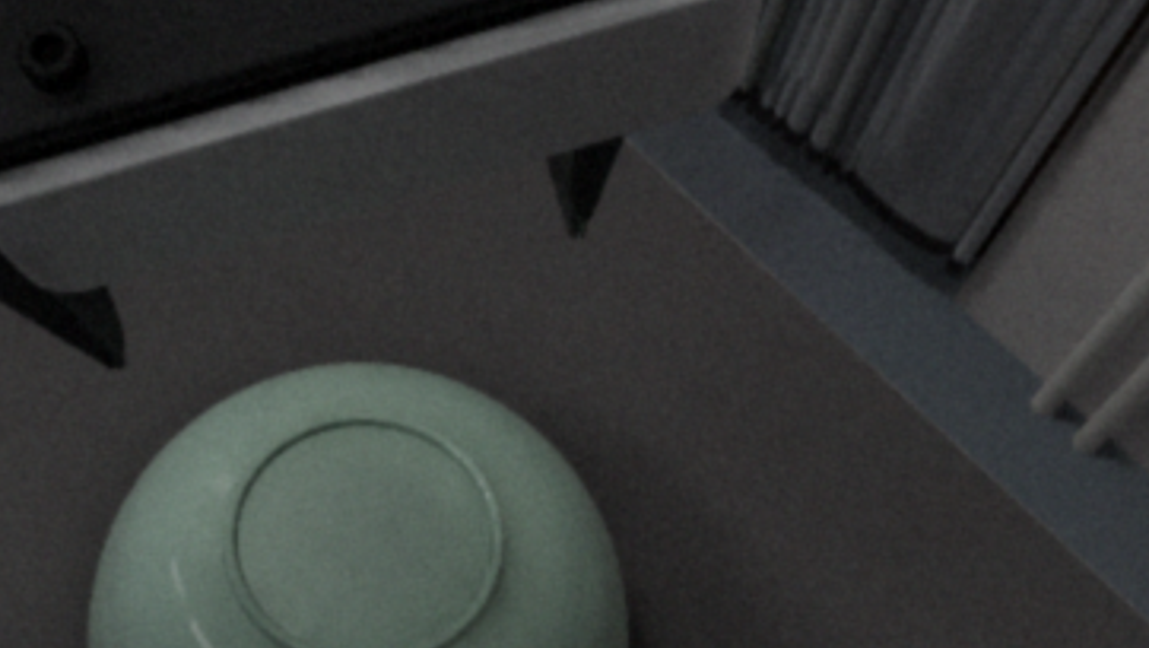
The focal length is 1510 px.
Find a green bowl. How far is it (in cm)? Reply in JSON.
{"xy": [306, 636], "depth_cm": 32.0}
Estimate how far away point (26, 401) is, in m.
0.409
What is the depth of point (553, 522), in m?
0.343
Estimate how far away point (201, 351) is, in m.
0.420
